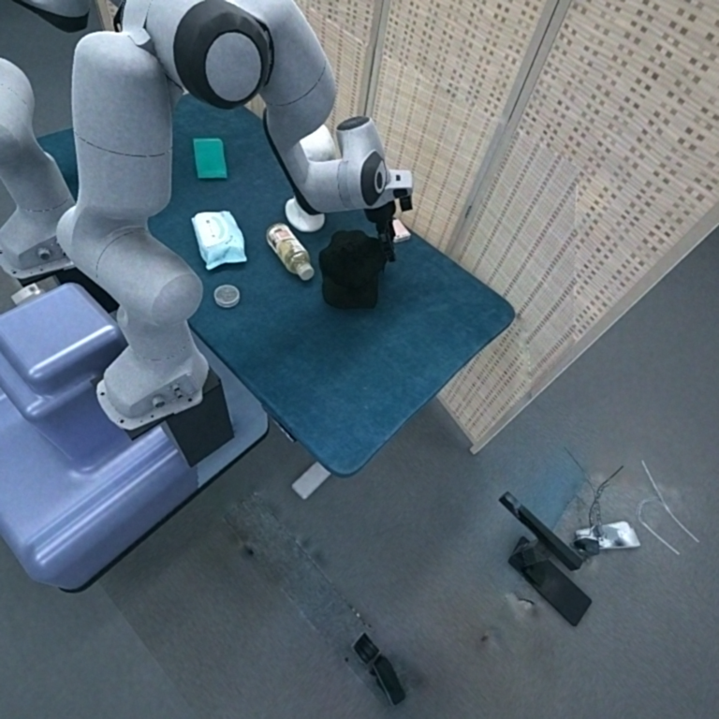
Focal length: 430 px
In the depth comparison of the point at column 186, row 1 and the teal-green block at column 203, row 151, the closer one is the point at column 186, row 1.
The estimated depth of the black rectangular equipment at column 527, row 561 from the camera is 149.7 centimeters.
Between the point at column 496, row 118 and the point at column 636, row 128, the one that lies farther from the camera is the point at column 496, row 118.
